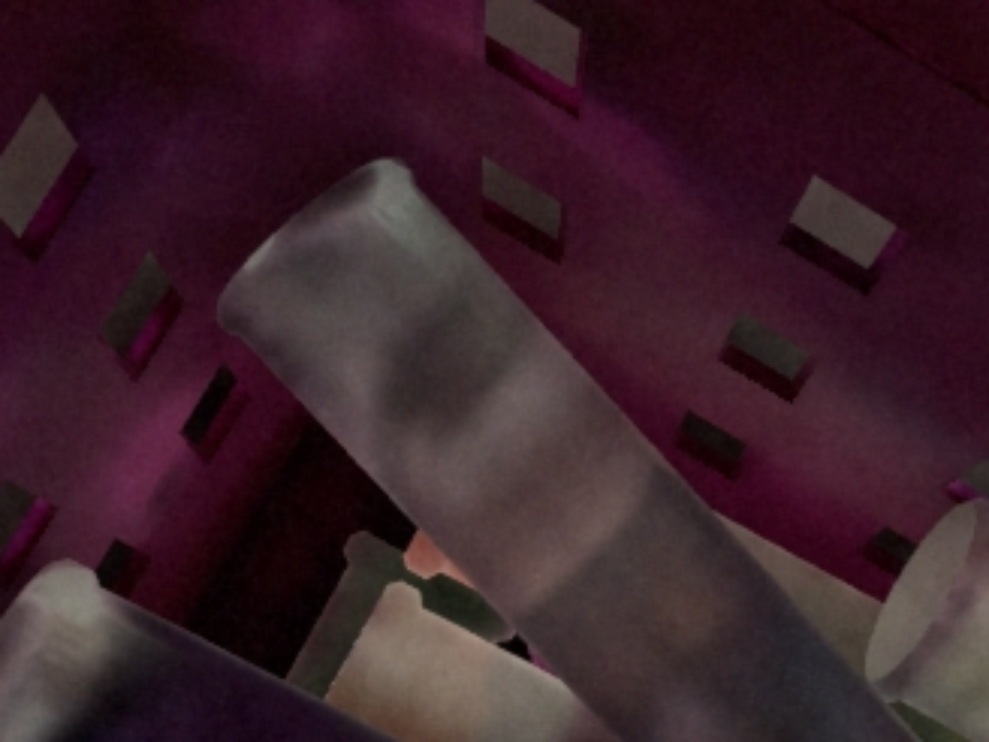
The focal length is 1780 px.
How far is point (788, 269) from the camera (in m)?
0.111
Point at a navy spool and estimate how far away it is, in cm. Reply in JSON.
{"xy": [158, 725], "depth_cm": 11.1}
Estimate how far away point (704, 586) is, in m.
0.116
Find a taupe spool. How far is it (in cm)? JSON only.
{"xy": [390, 291], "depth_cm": 11.2}
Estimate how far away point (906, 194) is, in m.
0.097
